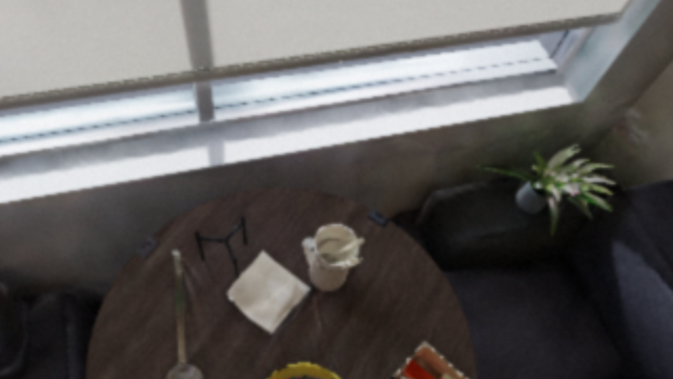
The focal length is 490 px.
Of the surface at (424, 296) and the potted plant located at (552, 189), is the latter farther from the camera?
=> Yes
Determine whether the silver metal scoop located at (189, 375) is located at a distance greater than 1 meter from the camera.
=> No
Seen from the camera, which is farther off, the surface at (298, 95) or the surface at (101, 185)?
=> The surface at (298, 95)
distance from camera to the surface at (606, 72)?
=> 1.68 meters
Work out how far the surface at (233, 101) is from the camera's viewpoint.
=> 1.53 meters
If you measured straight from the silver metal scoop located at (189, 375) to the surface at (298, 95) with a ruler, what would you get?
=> 0.97 meters
